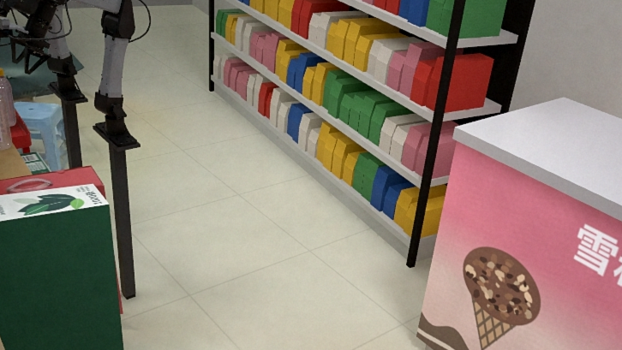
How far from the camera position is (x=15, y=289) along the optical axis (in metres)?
1.59

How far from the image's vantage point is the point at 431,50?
2.64 meters

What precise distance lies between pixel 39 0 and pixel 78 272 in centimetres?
77.6

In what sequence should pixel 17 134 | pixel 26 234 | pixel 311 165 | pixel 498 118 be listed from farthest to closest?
pixel 311 165 > pixel 17 134 > pixel 498 118 > pixel 26 234

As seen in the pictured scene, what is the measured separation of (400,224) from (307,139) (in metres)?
0.87

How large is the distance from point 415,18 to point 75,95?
135.9 centimetres

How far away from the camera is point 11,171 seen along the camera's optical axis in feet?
6.07

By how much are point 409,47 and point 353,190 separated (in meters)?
0.85

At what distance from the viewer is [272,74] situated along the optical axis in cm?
377.4

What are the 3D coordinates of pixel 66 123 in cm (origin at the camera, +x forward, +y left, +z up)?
(258.4, 96.7, 20.2)

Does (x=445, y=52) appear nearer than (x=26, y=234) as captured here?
No

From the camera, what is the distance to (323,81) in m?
3.33

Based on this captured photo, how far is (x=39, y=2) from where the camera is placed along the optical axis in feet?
6.08

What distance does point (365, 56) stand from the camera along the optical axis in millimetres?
2940

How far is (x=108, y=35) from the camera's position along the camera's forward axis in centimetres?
208.2

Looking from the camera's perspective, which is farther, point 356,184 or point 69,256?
point 356,184

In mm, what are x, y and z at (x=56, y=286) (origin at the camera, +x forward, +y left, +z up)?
(1642, 645, -284)
